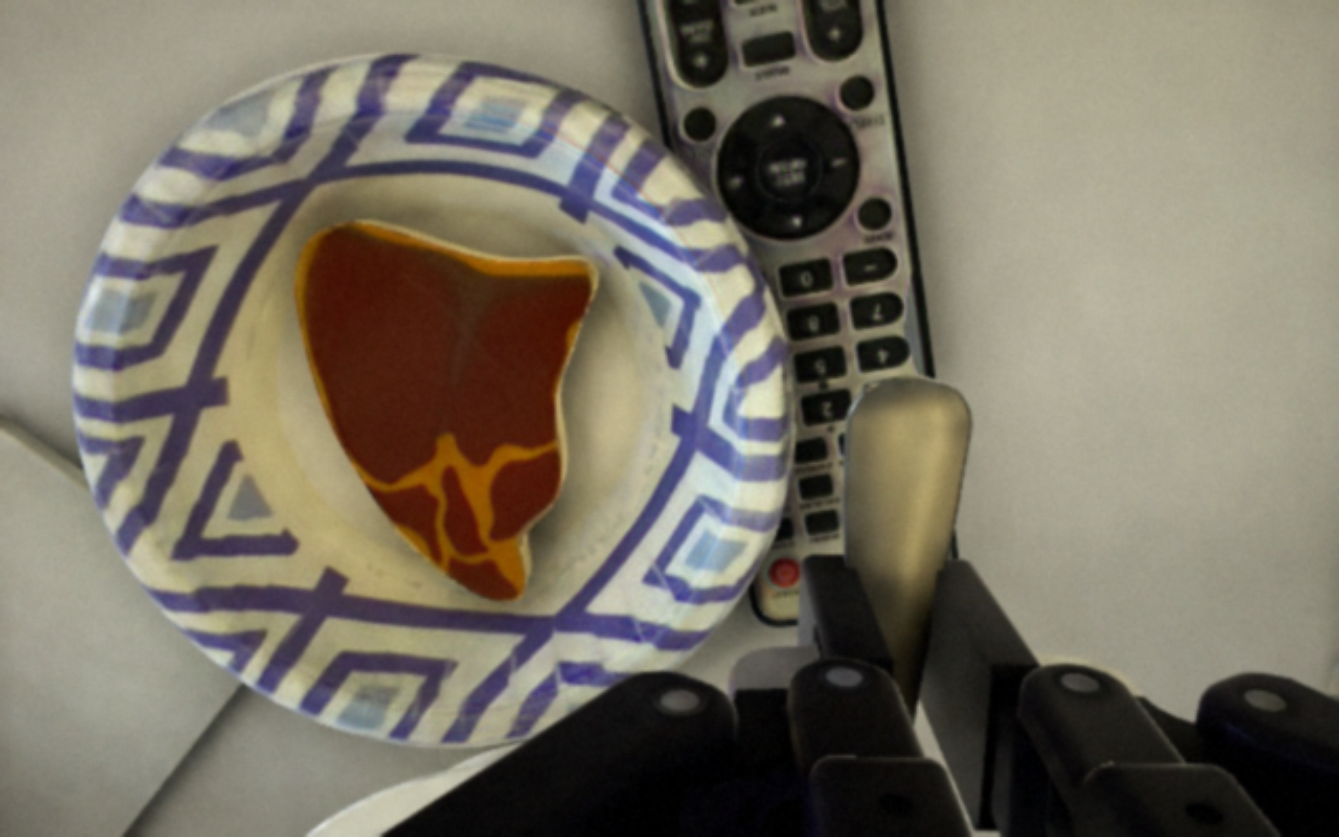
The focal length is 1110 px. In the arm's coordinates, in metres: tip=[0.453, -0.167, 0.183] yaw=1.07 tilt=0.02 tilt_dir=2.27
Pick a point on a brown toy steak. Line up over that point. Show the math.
Brown toy steak: pixel (429, 367)
Spot straight below the gripper: (815, 457)
Error right in the image: about -0.087 m
Error up in the image: about 0.019 m
Image right, in the arm's axes = (cos(yaw), sin(yaw)) = (cos(1.07), sin(1.07)) = (0.480, 0.877)
Image up, in the arm's axes = (-sin(yaw), cos(yaw)) = (-0.877, 0.480)
Move = error right * image right + error up * image up = -0.087 * (0.480, 0.877) + 0.019 * (-0.877, 0.480) = (-0.058, -0.067) m
Goal = tip + move = (0.453, -0.167) + (-0.058, -0.067) = (0.395, -0.234) m
Length of the move = sqrt((-0.058)^2 + (-0.067)^2) = 0.089 m
Already lined up (within 0.02 m)? 0.089 >= 0.02, so no
